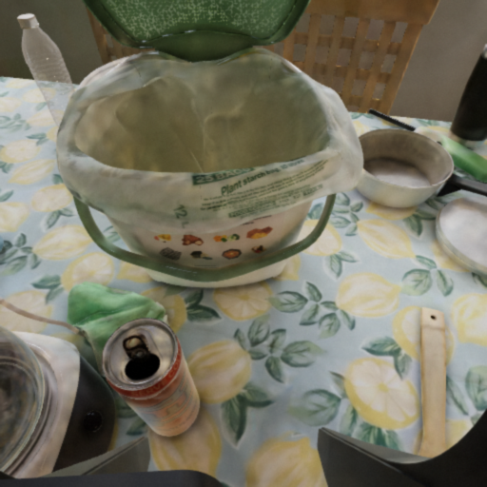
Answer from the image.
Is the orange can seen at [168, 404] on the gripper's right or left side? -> Confirmed: left.
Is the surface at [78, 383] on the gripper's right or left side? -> Confirmed: left.
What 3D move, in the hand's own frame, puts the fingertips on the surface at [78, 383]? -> The hand-frame displacement from the fingertips to the surface at [78, 383] is 0.155 m to the left, 0.126 m down and 0.173 m forward.
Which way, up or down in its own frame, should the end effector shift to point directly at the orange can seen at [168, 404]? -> You'd move down.
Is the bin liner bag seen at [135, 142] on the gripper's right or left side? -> Confirmed: left.
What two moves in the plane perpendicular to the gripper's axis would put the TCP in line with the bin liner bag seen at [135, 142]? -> Move 0.115 m to the left and 0.096 m up.
